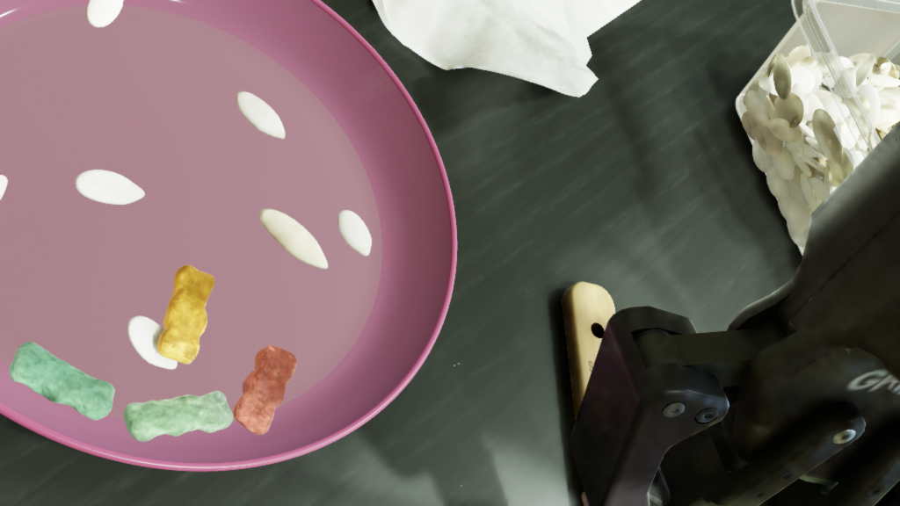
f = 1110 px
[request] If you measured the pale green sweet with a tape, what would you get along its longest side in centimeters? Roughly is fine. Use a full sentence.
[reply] Lengthwise, the pale green sweet comes in at around 3 centimeters.
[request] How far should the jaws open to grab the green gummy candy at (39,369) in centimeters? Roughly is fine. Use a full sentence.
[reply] For the green gummy candy at (39,369), the width is 1 centimeter.
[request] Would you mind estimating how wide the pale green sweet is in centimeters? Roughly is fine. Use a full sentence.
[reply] Measured across, the pale green sweet comes to 1 centimeter.
